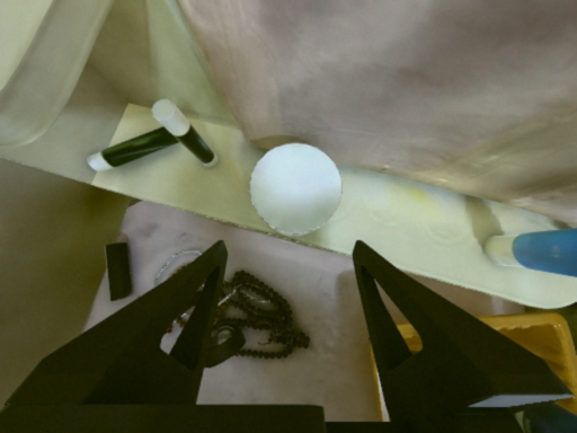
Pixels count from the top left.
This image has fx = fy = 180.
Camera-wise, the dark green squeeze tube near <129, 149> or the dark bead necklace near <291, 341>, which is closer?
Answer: dark green squeeze tube
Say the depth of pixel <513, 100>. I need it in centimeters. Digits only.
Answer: 8.3
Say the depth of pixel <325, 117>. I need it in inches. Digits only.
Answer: 4.7
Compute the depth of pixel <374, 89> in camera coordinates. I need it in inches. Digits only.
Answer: 3.6
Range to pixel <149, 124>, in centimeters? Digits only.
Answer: 19.4
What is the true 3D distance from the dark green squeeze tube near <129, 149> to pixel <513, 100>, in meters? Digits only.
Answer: 0.269
